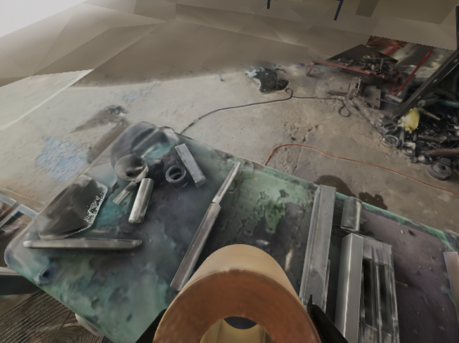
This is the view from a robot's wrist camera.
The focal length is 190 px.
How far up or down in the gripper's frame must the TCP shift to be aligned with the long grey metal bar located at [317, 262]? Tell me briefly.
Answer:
It's 2.5 centimetres down.
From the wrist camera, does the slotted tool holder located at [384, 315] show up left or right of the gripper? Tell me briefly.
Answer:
The slotted tool holder lies to the gripper's right.
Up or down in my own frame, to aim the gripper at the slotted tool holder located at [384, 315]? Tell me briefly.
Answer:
It's down in the gripper's frame.
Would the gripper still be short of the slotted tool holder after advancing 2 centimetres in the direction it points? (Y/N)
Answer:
Y.
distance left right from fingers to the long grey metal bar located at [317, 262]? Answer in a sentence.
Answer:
The lateral shift required before the jaws line up with the long grey metal bar located at [317, 262] is 5.6 centimetres to the right.
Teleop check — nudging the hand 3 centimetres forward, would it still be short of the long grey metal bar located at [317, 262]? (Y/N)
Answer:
Y.
